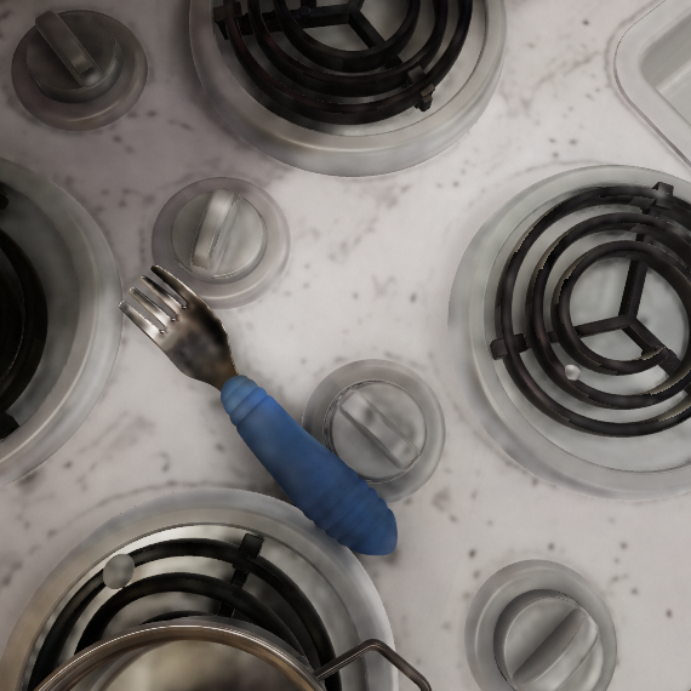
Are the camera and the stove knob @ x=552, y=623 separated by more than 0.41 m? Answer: No
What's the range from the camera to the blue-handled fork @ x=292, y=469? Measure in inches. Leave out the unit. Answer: 7.1
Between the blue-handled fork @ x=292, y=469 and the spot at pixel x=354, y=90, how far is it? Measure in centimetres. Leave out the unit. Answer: 14.6
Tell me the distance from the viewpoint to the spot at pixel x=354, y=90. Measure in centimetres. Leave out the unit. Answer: 21.0
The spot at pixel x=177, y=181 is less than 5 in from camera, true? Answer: No
